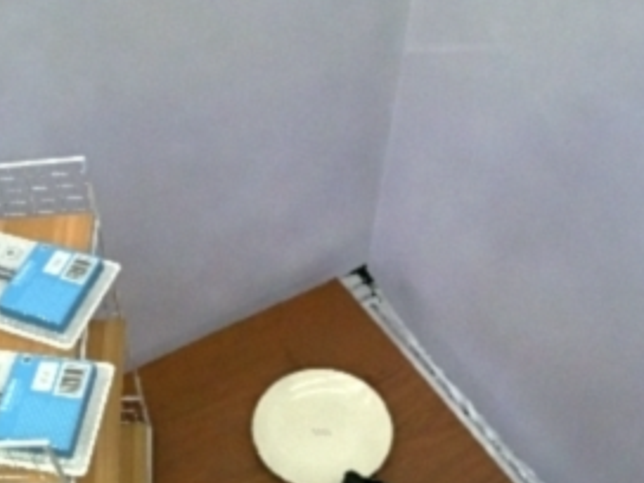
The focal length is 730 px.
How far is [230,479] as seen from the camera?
945mm

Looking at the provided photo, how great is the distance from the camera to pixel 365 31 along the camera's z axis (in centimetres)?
89.9

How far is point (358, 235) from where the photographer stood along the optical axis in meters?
1.187

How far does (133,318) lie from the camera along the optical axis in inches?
38.93

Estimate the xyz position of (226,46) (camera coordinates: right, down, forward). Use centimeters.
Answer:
(-10.5, -21.8, 79.0)

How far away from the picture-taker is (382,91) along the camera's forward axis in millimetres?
991

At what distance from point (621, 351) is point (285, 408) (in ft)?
1.573

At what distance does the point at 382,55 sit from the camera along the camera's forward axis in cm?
94.5

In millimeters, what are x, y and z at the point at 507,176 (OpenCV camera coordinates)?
(223, -81, 861)

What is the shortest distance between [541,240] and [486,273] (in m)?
0.127

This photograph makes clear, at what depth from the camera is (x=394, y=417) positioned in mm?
1033

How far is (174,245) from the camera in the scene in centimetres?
94.6

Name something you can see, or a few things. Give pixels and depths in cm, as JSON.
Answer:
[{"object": "cream round plate", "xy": [323, 439], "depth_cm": 99.6}]
